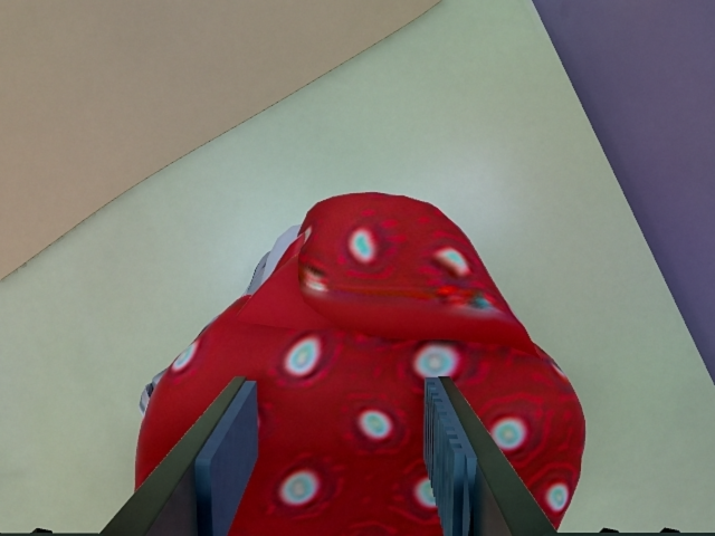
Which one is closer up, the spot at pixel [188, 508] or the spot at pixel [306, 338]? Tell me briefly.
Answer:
The closer one is the spot at pixel [188, 508].
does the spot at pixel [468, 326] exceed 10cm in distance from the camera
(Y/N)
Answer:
Y
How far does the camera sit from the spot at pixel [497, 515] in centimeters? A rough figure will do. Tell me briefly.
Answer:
It's about 8cm away.
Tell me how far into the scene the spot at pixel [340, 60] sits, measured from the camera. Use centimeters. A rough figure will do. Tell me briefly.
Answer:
28cm, roughly.
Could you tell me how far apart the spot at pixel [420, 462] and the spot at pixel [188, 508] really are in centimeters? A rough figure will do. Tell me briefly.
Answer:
Around 9cm.
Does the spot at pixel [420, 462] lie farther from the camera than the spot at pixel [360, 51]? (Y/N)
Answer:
N
